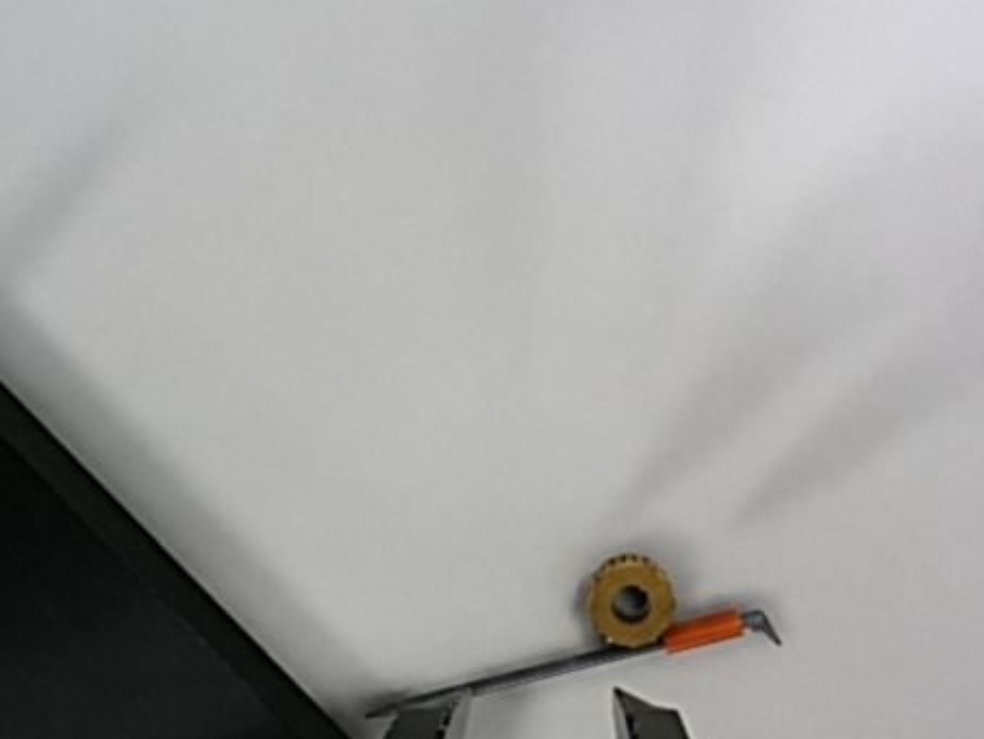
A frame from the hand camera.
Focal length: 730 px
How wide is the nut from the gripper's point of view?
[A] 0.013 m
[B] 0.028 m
B

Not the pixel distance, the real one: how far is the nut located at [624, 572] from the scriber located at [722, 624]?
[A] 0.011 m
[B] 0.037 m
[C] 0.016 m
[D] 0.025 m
B

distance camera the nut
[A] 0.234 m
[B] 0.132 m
A

